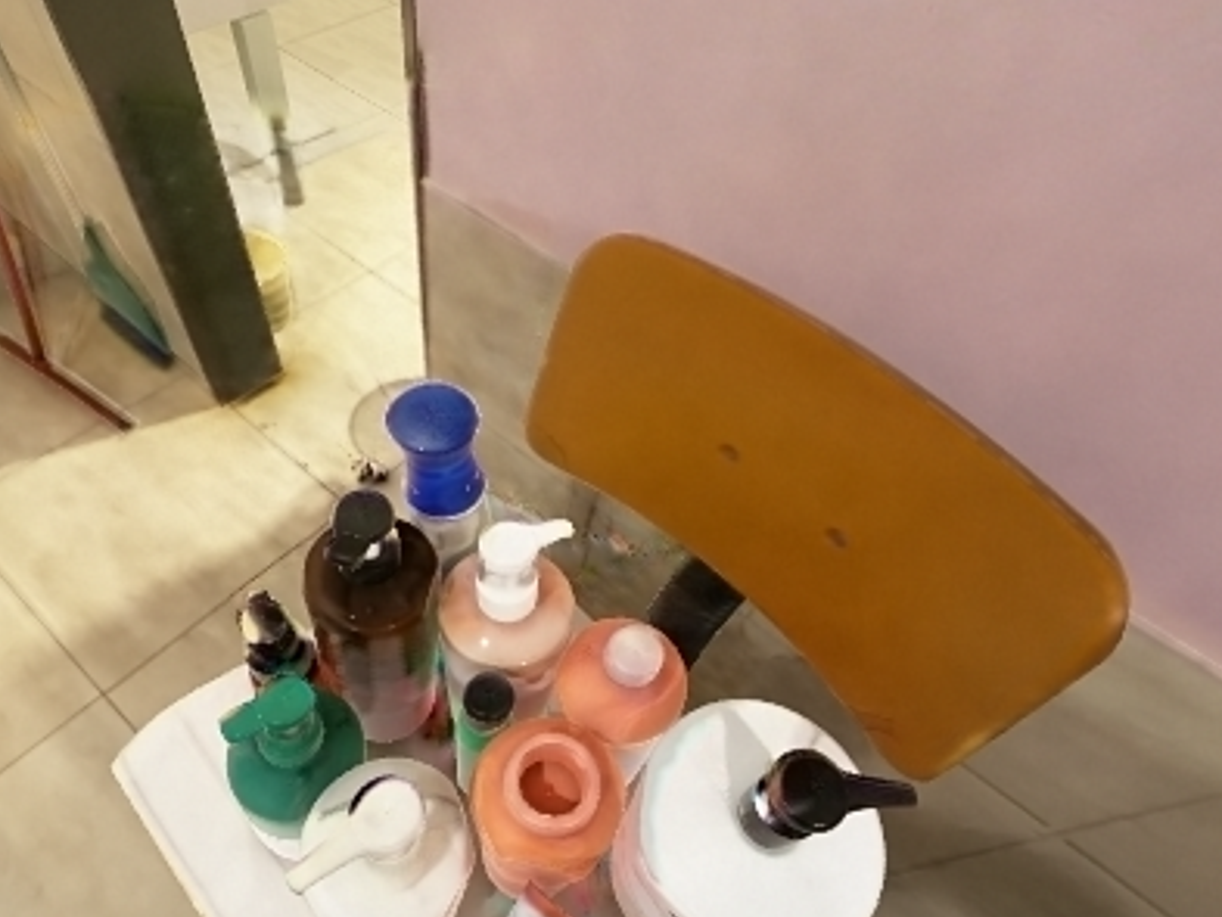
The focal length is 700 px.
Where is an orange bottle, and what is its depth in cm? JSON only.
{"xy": [548, 775], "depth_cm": 37.0}
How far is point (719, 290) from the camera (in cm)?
39.8
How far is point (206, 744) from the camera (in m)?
0.536
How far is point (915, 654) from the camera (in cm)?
40.8
